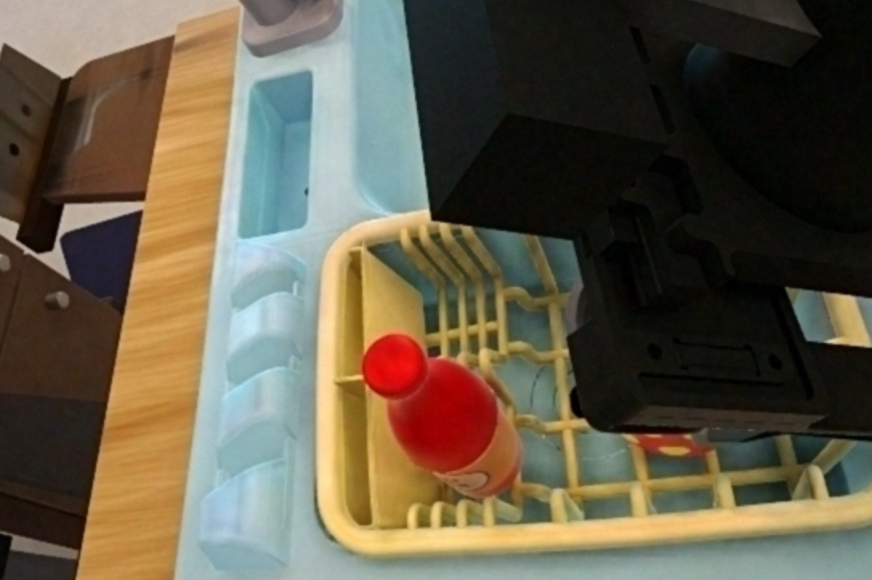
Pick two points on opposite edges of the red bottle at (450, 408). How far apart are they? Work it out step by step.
True span ≈ 3.5 cm
Edge pixels: (396, 442), (488, 385)
Span in pixels = sqrt((488 - 396)^2 + (442 - 385)^2) = 108 px
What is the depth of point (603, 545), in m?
0.24
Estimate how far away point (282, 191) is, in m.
0.41
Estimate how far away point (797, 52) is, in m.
0.15
